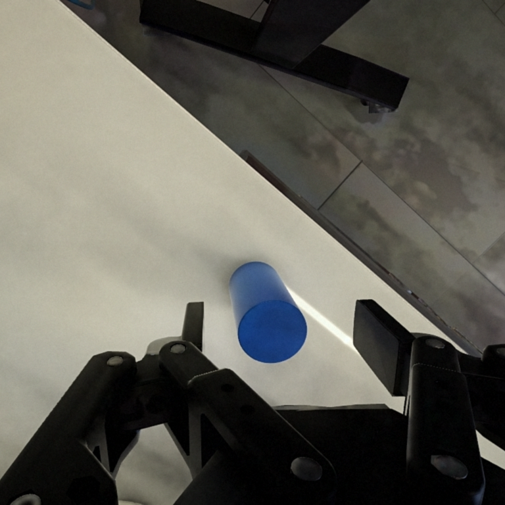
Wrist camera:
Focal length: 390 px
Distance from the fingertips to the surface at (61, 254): 12.4 centimetres.
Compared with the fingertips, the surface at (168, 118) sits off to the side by 5.0 centimetres to the left.
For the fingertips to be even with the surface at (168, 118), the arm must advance 5.2 centimetres.
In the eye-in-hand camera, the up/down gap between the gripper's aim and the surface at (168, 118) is 8.5 centimetres up.
